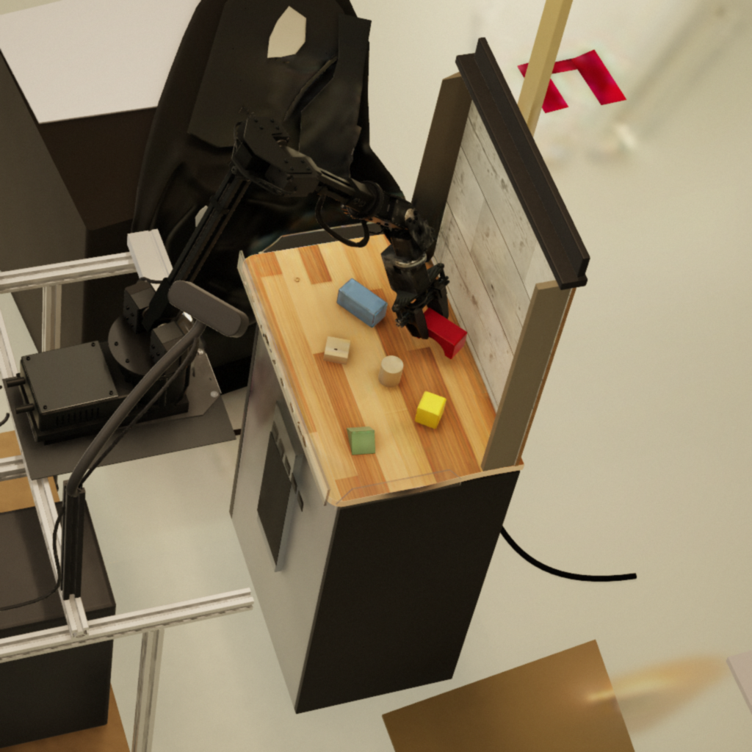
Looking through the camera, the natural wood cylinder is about 267 cm away.
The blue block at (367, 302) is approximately 4 cm in width.
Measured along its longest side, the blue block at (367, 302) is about 7 cm.
